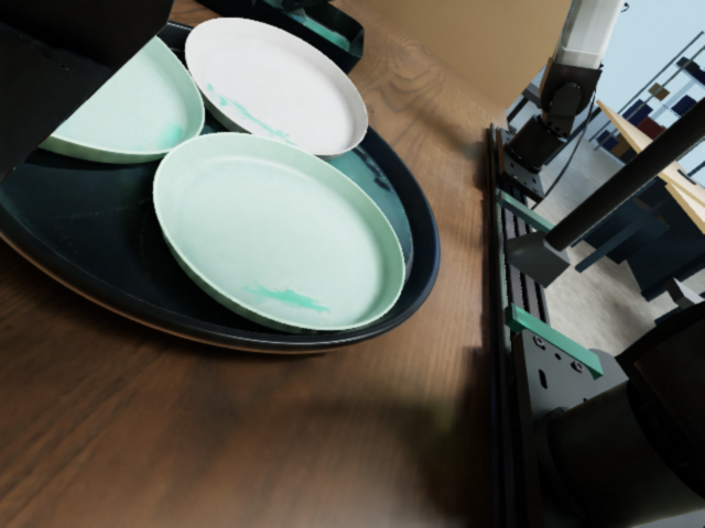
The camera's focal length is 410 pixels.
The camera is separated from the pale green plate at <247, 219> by twenty-nine centimetres.
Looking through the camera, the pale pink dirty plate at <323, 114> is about forty-three centimetres away.
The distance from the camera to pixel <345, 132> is forty-four centimetres.
